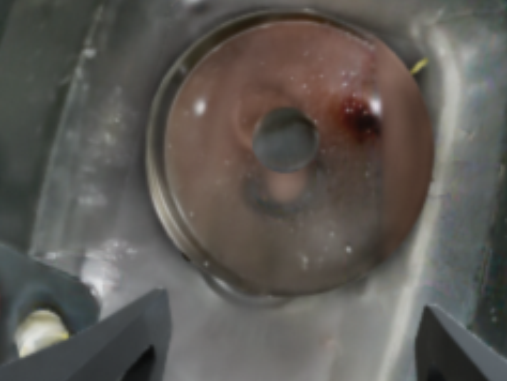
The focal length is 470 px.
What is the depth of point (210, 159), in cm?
34.4
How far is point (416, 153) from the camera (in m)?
0.36
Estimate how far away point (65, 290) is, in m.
0.25
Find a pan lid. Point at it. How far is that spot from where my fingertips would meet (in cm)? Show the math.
Where the fingertips would meet: at (294, 317), depth ~ 11.3 cm
Pan lid: at (330, 163), depth ~ 33.9 cm
Forward = object depth - fingertip depth = 33.9 - 11.3 = 22.6 cm
Right of the fingertips ~ 2.6 cm
Down from the fingertips ~ -4.8 cm
Straight-line distance = sqrt(forward**2 + right**2 + down**2) = sqrt(22.6**2 + 2.6**2 + (-4.8)**2) = 23.2 cm
